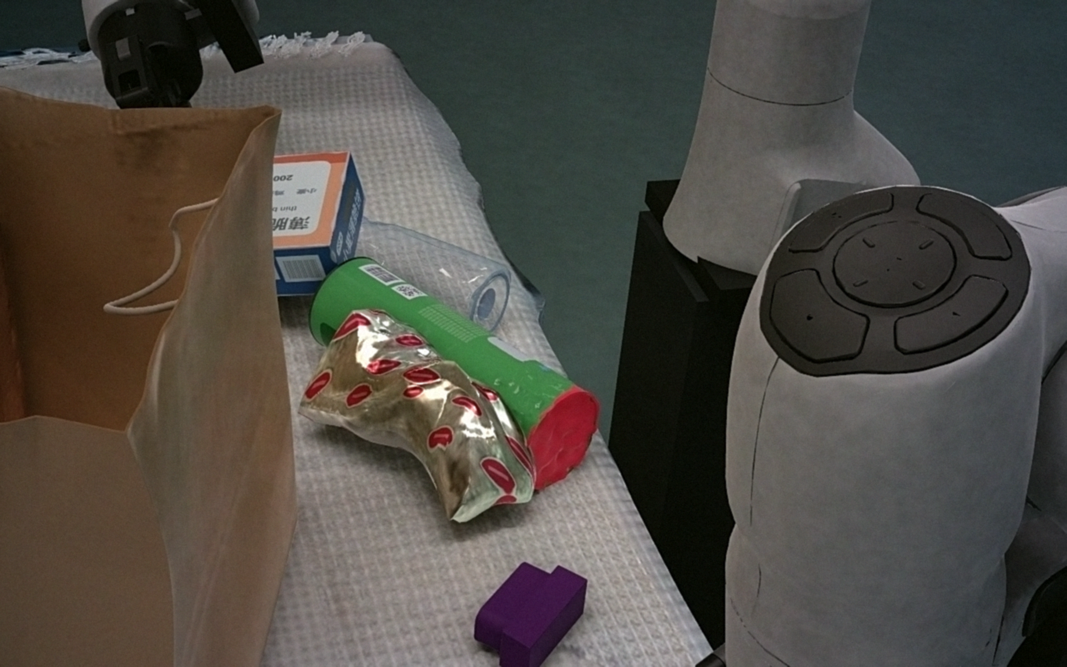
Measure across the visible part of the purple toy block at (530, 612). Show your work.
Physical size ≈ 4.5 cm
Endpoints: (499, 587), (562, 638)
Size in pixels = √((562 - 499)² + (638 - 587)²) = 81 px
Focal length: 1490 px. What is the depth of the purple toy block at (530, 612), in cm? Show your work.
Distance from the camera = focal length × physical size / size in pixels = 1490 × 4.5 / 81 = 82.8 cm
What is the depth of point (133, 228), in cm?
77.0
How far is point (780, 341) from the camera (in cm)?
39.4
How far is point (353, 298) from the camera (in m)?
0.985
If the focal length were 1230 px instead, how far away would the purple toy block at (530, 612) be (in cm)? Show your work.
Distance from the camera = focal length × physical size / size in pixels = 1230 × 4.5 / 81 = 68.3 cm
